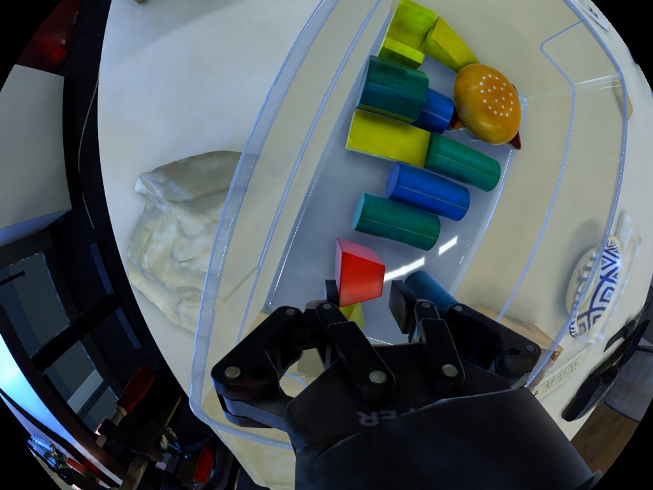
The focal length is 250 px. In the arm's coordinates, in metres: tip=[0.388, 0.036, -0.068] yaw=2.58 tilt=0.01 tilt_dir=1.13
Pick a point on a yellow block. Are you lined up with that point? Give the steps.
Yellow block: pixel (369, 136)
Going straight down, the gripper lands at: (356, 275)
Gap right in the picture ~ 0.002 m
Gap up in the picture ~ 0.108 m
Picture right, in the arm's axes = (cos(yaw), sin(yaw)) = (cos(2.58), sin(2.58)) = (-0.846, 0.533)
Picture up, in the arm's axes = (-sin(yaw), cos(yaw)) = (-0.533, -0.846)
Move = gap right * picture right + gap up * picture up = 0.002 * (-0.846, 0.533) + 0.108 * (-0.533, -0.846) = (-0.059, -0.090) m
Goal = tip + move = (0.388, 0.036) + (-0.059, -0.090) = (0.329, -0.054) m
Distance to move = sqrt((-0.059)**2 + (-0.090)**2) = 0.108 m
Lined up (within 0.02 m)? 0.108 >= 0.02, so no
